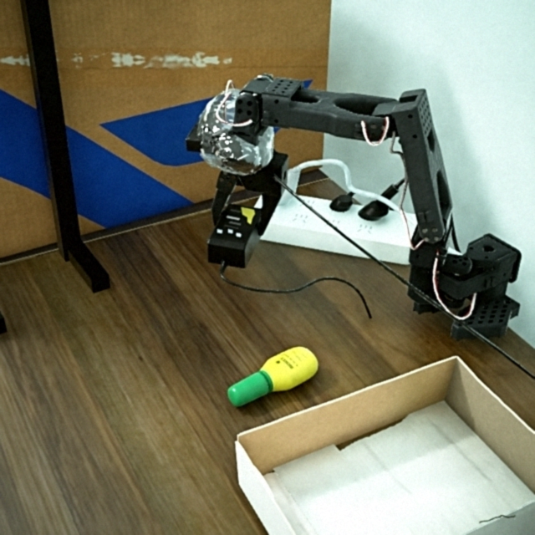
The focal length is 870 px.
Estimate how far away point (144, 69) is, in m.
1.021
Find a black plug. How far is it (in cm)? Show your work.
Location: (343, 201)
Edges: (329, 208), (352, 199)
Size in the image = sqrt((352 - 329)**2 + (208 - 199)**2) = 25 px
True size ~ 3.1 cm
Distance = focal length * true size / size in the image = 870 * 3.1 / 25 = 107.9 cm
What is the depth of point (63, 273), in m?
1.033
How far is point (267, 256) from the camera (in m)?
1.067
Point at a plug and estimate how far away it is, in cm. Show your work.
Location: (378, 212)
Edges: (367, 203), (380, 219)
Size in the image = sqrt((380 - 367)**2 + (219 - 203)**2) = 21 px
True size ~ 2.6 cm
Distance = focal length * true size / size in the image = 870 * 2.6 / 21 = 107.7 cm
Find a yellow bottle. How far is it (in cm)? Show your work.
Location: (274, 374)
Edges: (281, 353), (296, 385)
Size in the image = sqrt((296 - 281)**2 + (385 - 353)**2) = 35 px
True size ~ 3.6 cm
Distance = focal length * true size / size in the image = 870 * 3.6 / 35 = 89.5 cm
